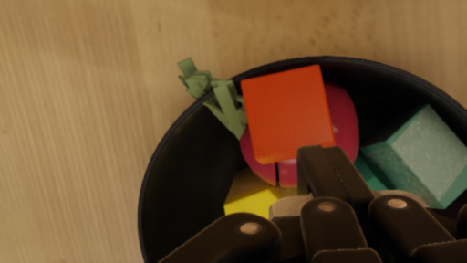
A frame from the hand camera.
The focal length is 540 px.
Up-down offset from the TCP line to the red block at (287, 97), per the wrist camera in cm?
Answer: Moving 0.9 cm up aligns it.
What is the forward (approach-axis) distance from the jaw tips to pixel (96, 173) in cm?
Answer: Estimated 15.0 cm.
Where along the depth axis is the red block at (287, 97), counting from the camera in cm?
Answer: Approximately 21.5 cm.
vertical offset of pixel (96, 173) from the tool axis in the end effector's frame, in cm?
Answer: The up/down offset of pixel (96, 173) from the tool axis, in the gripper's own frame, is 6.3 cm down.
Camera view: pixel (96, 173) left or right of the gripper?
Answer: Left, judging by the image.
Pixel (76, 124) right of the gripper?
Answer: no
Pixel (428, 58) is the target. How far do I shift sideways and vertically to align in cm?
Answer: That's 8.3 cm to the right and 1.0 cm up.
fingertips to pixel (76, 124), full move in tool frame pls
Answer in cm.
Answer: Measured from the fingertips in the gripper frame, pixel (76, 124) lies 10.7 cm to the left, 3.3 cm down and 15.1 cm forward.
